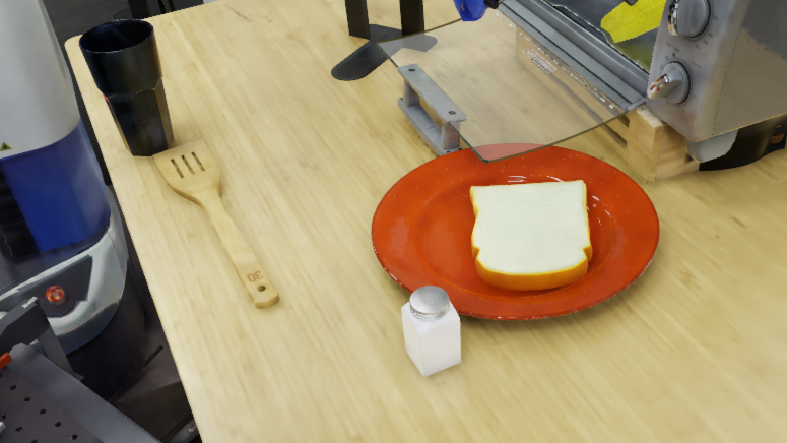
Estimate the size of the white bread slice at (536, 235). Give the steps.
Actual size ≈ 10.4 cm
Endpoints: (471, 239), (589, 233)
Size in the image = √((589 - 471)² + (239 - 233)²) = 118 px
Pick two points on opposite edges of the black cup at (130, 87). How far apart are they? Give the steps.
Actual size ≈ 6.7 cm
Endpoints: (105, 99), (163, 74)
Size in the image = √((163 - 105)² + (99 - 74)²) = 63 px
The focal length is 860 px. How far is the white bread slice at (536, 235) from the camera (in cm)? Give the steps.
Distance from the camera = focal length · actual size / size in the image = 860 · 10.4 / 118 = 75.8 cm
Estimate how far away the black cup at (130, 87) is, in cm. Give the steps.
Distance from the camera = focal length · actual size / size in the image = 860 · 6.7 / 63 = 91.5 cm
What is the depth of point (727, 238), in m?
0.78
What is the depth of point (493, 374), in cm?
68.0
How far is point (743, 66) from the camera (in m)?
0.73
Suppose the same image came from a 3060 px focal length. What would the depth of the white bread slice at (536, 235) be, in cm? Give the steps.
Distance from the camera = focal length · actual size / size in the image = 3060 · 10.4 / 118 = 269.7 cm
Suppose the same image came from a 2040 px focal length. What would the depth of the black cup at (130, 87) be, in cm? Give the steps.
Distance from the camera = focal length · actual size / size in the image = 2040 · 6.7 / 63 = 217.0 cm
